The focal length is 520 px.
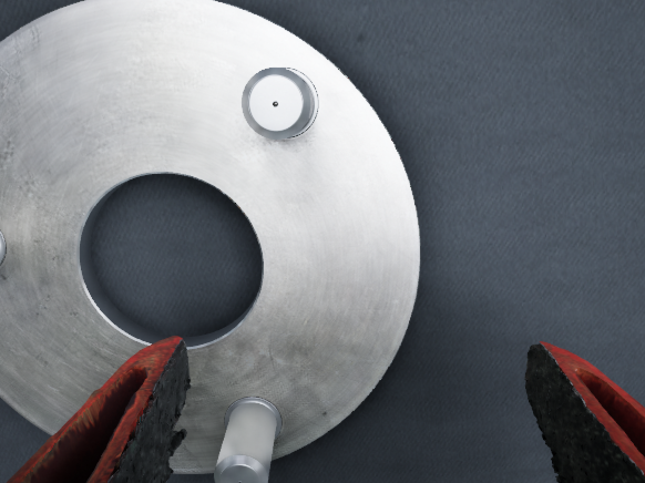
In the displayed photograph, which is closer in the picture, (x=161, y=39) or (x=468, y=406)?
(x=161, y=39)

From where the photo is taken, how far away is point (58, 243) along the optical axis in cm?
14.0

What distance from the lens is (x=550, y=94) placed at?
0.451ft

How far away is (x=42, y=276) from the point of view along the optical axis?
14.3 cm

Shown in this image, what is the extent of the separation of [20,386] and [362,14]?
0.469 feet

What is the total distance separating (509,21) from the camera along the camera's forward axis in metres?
0.13

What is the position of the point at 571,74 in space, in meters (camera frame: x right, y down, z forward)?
(0.065, -0.044, 0.136)

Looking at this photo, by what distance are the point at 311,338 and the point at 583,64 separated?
0.10m

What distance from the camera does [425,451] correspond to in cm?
16.7

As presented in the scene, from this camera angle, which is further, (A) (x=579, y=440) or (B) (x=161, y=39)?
(B) (x=161, y=39)

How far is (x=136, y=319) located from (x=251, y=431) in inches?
1.91

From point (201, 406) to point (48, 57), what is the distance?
0.338 feet

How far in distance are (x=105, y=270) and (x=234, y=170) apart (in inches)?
2.02

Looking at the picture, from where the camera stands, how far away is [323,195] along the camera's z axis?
136mm

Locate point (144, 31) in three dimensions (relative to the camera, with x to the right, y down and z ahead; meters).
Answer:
(-0.043, -0.051, 0.126)

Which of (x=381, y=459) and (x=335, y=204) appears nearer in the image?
(x=335, y=204)

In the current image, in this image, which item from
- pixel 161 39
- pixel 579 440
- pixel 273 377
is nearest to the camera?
pixel 579 440

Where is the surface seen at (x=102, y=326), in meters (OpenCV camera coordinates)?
(-0.063, 0.024, 0.147)

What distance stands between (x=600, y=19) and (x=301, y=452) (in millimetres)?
151

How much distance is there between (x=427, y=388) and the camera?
16.1 cm

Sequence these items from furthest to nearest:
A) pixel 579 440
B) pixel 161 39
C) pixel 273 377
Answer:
pixel 273 377 > pixel 161 39 > pixel 579 440

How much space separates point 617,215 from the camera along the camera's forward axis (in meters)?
0.15

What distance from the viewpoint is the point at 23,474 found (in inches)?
2.47
